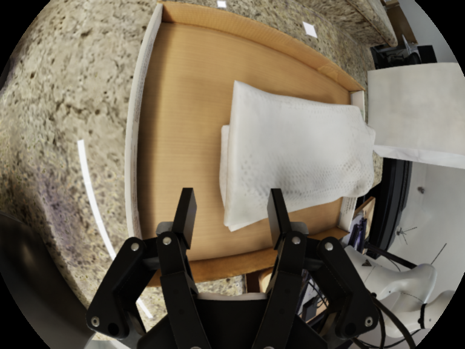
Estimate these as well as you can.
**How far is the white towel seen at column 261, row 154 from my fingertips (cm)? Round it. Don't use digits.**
Six centimetres

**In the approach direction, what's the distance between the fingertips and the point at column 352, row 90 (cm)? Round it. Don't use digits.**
Twenty-five centimetres

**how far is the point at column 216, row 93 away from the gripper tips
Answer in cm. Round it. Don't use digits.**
Thirteen centimetres

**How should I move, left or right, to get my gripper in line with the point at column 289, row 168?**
Right

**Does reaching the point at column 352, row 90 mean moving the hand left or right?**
Right

